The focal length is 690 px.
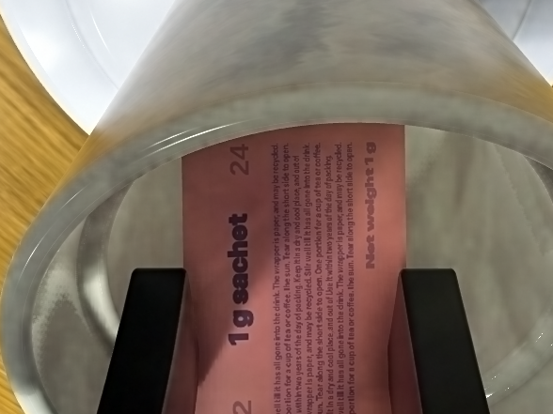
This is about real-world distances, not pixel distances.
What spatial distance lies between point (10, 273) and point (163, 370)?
2.1 centimetres

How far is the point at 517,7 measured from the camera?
212mm

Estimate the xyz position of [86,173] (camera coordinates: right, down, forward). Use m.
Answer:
(-0.019, -0.003, 0.072)

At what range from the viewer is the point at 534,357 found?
11.4 centimetres

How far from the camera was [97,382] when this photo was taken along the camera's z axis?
0.360 ft

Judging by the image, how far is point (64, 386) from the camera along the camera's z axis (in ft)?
0.333

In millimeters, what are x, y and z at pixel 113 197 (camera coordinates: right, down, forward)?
(-22, -1, 95)

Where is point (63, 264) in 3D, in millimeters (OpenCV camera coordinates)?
(-28, 8, 93)

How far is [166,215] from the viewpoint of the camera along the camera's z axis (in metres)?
0.139

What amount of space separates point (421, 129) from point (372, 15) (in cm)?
9.3

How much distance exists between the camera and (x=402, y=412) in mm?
88

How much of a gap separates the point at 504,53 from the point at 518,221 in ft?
0.141

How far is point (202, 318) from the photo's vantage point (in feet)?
0.341

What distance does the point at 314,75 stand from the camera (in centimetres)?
6.8

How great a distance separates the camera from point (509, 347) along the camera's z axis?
0.385 feet

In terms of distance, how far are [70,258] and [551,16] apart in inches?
7.13

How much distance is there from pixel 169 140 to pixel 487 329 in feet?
0.260
